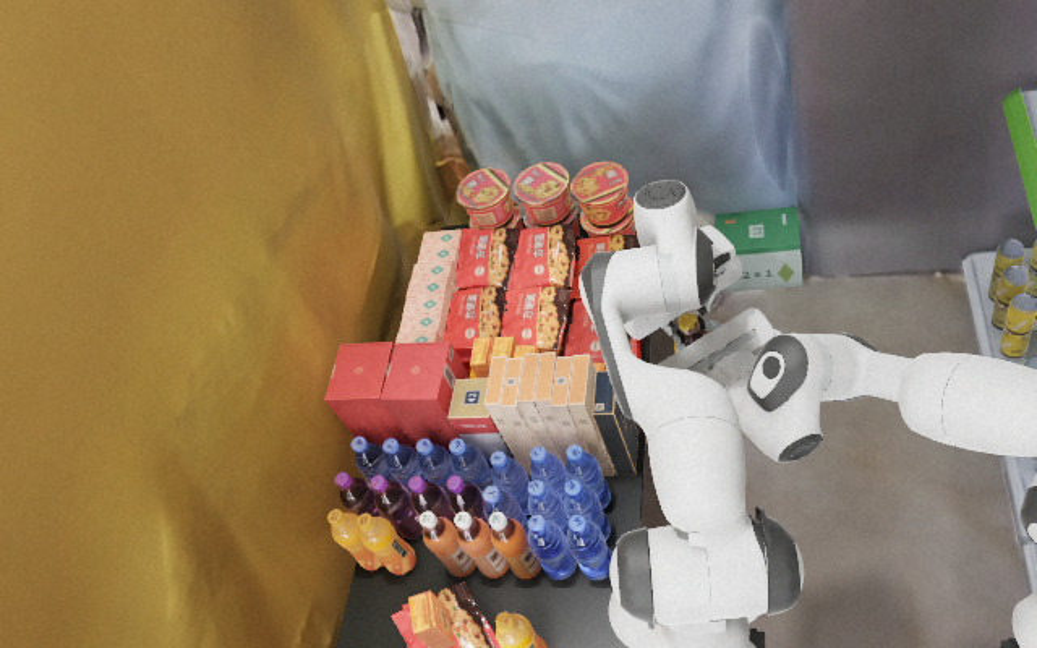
Input: Tell me if the noodle packet at <548, 247> would slide into a 0.09 m opening without touching the sides. True or false?
Output: False.
Input: Set the gripper width for the noodle tub at <610, 187>: how wide is it? Tell me briefly.
Output: About 0.13 m across.
Input: Depth reading at the noodle tub at <610, 187>? Answer in a sentence.
Output: The depth is 2.12 m.
